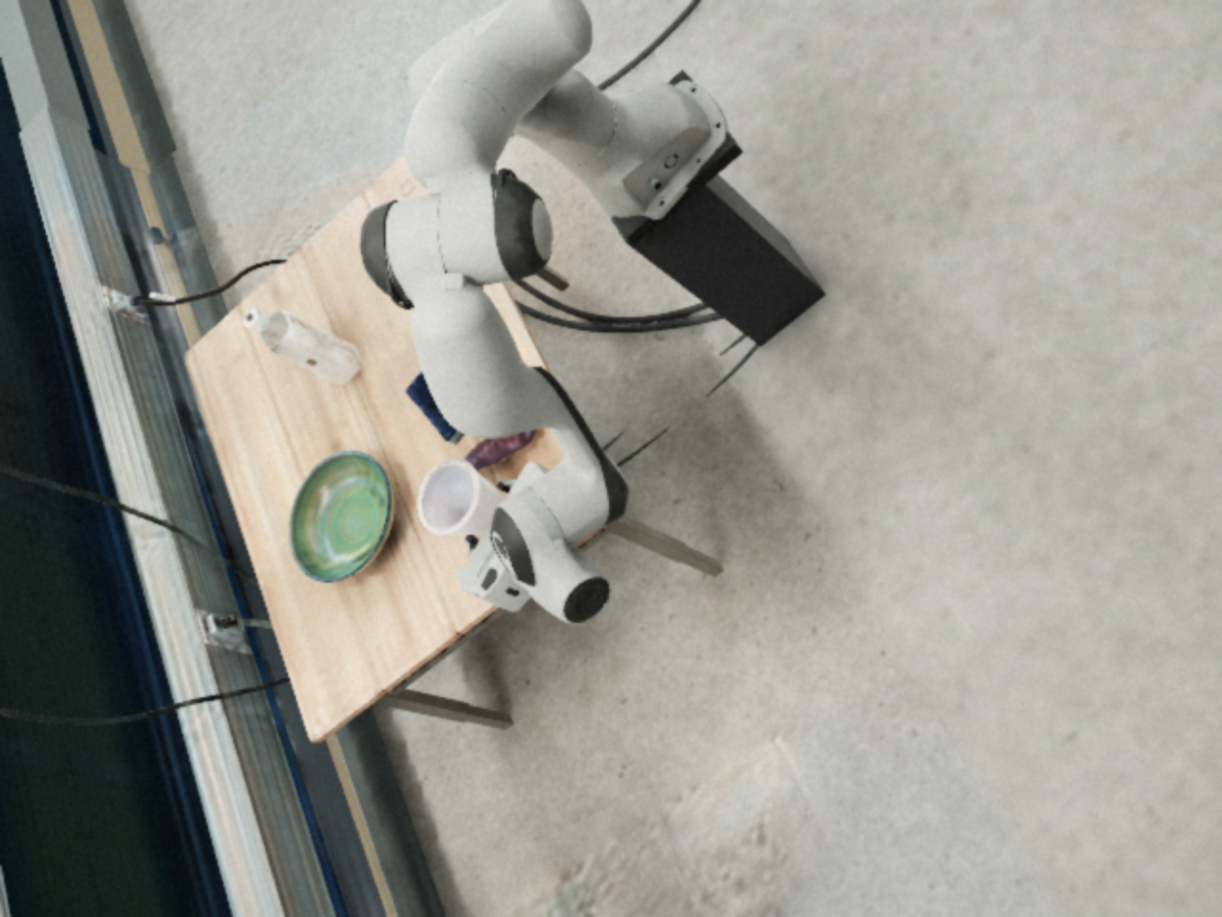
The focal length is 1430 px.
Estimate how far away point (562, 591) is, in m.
1.766
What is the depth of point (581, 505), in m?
1.768
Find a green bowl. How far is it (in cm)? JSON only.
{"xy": [333, 545], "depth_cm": 219.0}
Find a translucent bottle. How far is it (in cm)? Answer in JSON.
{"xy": [298, 333], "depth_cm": 216.0}
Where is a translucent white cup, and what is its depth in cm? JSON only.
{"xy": [470, 497], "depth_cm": 203.7}
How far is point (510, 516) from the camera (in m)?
1.754
